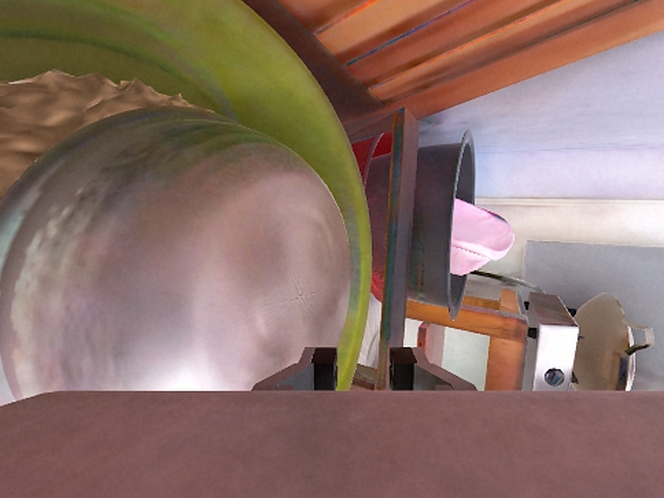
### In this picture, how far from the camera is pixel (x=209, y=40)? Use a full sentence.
Seen from the camera, pixel (x=209, y=40) lies at a depth of 157 mm.

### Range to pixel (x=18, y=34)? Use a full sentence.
From the viewpoint of this photo, pixel (x=18, y=34) is 131 mm away.

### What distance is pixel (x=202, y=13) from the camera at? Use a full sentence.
Seen from the camera, pixel (x=202, y=13) lies at a depth of 136 mm.

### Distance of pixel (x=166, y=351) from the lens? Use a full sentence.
The distance from the camera to pixel (x=166, y=351) is 116 mm.

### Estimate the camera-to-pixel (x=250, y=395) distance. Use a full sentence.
Pixel (x=250, y=395) sits 81 mm from the camera.

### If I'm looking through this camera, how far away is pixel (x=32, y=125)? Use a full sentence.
Pixel (x=32, y=125) lies at roughly 132 mm from the camera.

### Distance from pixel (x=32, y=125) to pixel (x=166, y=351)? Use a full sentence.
The 3D distance between pixel (x=166, y=351) and pixel (x=32, y=125) comes to 108 mm.

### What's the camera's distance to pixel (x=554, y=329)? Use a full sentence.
The z-distance from the camera to pixel (x=554, y=329) is 676 mm.

